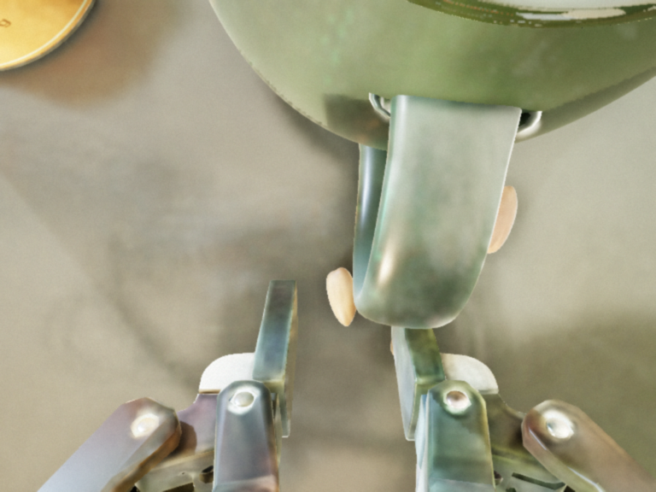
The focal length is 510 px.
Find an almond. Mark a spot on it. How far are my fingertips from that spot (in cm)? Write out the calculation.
Where the fingertips would meet: pixel (343, 305), depth ~ 14.8 cm
Almond: pixel (342, 292), depth ~ 16.0 cm
Forward = object depth - fingertip depth = 16.0 - 14.8 = 1.2 cm
Right of the fingertips ~ 0.0 cm
Down from the fingertips ~ -0.3 cm
Total distance = sqrt(forward**2 + right**2 + down**2) = sqrt(1.2**2 + 0.0**2 + (-0.3)**2) = 1.2 cm
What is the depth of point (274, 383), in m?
0.113
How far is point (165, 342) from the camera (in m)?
0.168
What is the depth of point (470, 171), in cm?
7.1
